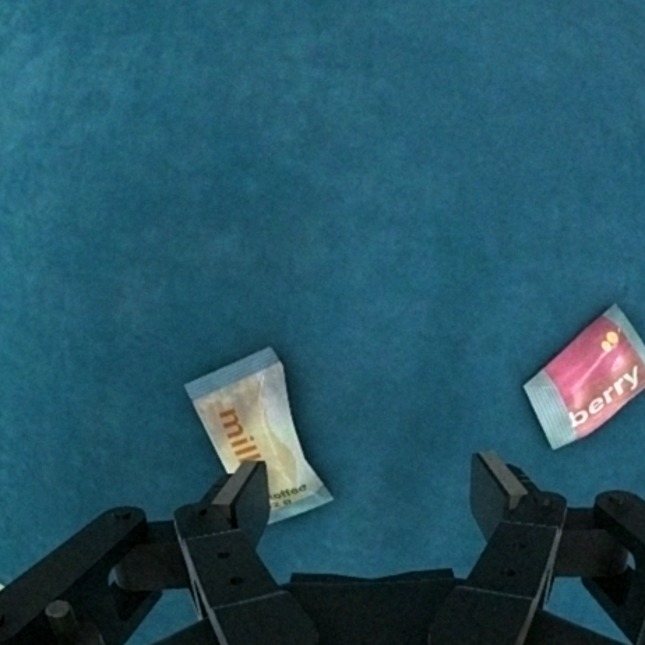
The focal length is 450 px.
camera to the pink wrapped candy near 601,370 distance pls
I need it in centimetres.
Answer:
Roughly 16.1 centimetres.
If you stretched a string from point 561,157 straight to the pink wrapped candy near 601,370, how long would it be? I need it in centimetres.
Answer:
Roughly 9.4 centimetres.
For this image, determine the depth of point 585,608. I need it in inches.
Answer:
Roughly 7.2 inches.
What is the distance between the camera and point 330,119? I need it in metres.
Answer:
Roughly 0.179 metres.
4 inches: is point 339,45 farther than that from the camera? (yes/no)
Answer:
Yes.
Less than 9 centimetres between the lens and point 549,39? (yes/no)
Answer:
No.
